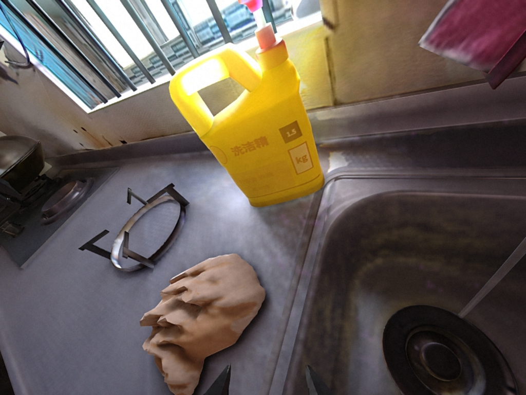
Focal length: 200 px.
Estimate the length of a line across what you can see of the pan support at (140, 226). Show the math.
Physical size ≈ 21.0 cm
Edges: (111, 263), (174, 186)
Size in the image = √((174 − 111)² + (263 − 186)²) = 99 px
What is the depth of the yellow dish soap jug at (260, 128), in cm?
26.6
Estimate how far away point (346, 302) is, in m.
0.377
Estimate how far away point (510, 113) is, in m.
0.271
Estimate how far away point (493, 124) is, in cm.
28.4
